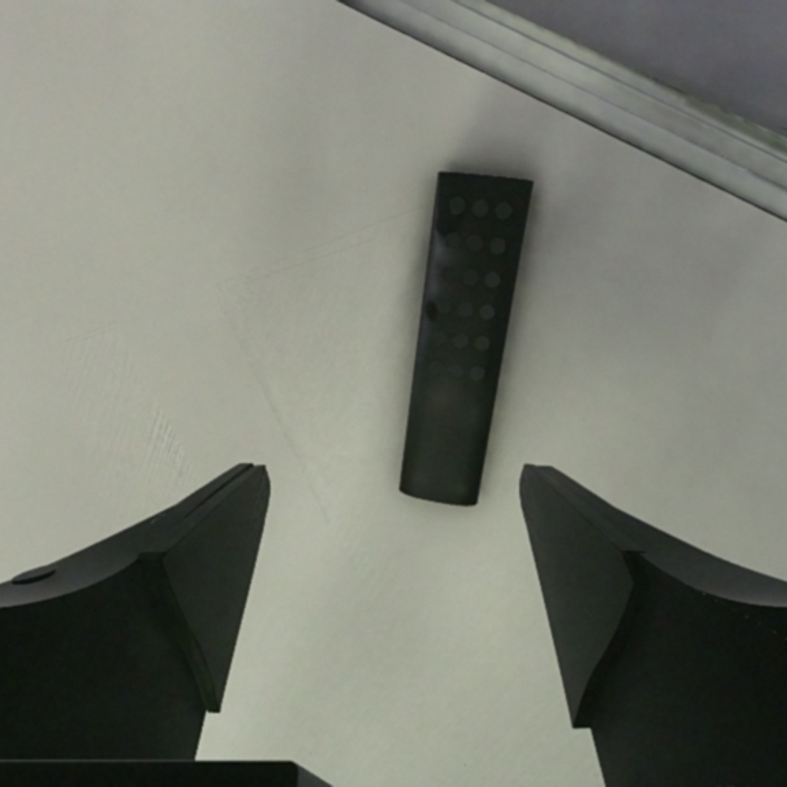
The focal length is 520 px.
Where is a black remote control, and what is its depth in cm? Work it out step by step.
Position in the image: (482, 238)
Edge pixels: (439, 502), (486, 174)
Size in pixels = sqrt((486 - 439)^2 + (502 - 174)^2) = 331 px
Real size ≈ 15.0 cm
Distance = focal length * real size / size in pixels = 520 * 15.0 / 331 = 23.6 cm
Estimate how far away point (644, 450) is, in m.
0.25
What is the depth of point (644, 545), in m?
0.10
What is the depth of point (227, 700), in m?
0.34
